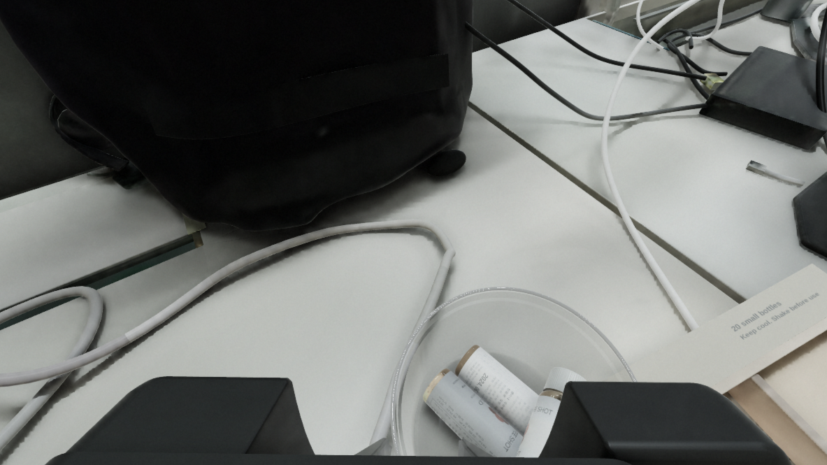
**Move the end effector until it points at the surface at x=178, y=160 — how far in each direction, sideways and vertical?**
Left 200 millimeters and up 87 millimeters

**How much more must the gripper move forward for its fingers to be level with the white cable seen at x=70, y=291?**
136 millimeters

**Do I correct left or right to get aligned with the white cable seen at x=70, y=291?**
Left

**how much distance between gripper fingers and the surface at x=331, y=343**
130 millimeters

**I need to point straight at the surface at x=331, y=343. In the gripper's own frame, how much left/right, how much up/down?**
Left 66 millimeters and down 32 millimeters

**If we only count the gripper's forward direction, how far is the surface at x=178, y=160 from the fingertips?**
180 millimeters

